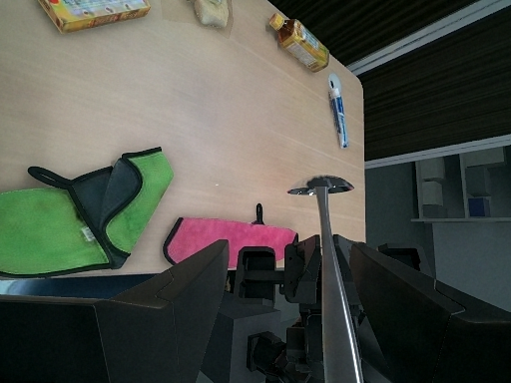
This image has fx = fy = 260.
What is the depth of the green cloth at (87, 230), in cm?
36.9
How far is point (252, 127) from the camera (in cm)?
61.4
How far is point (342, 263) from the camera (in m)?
0.209
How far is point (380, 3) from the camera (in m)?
0.954
